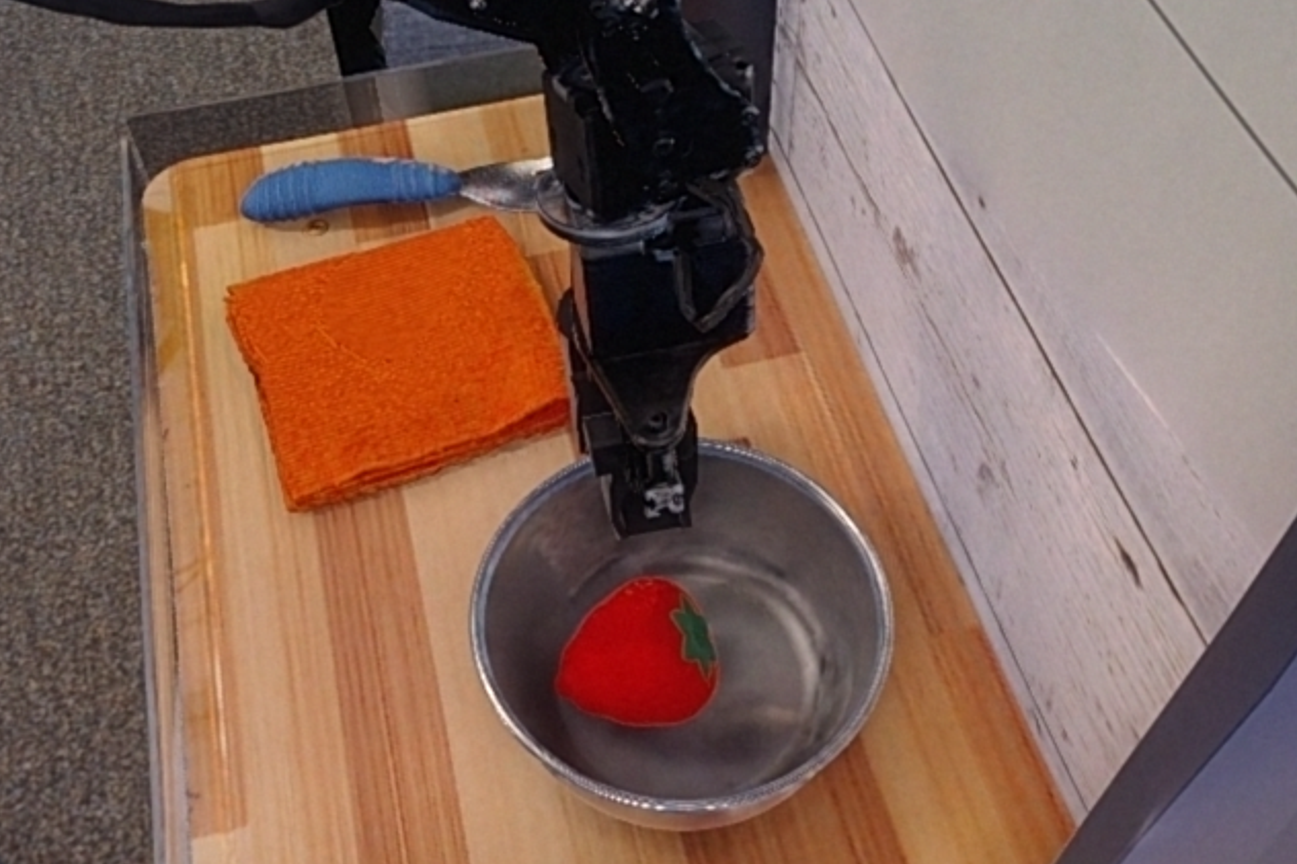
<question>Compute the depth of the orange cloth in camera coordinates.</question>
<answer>Looking through the camera, the orange cloth is about 50.8 centimetres away.</answer>
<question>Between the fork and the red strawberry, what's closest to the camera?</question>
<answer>Comparing the fork and the red strawberry, the smaller distance from the camera belongs to the red strawberry.</answer>
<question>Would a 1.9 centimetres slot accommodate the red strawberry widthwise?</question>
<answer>no</answer>
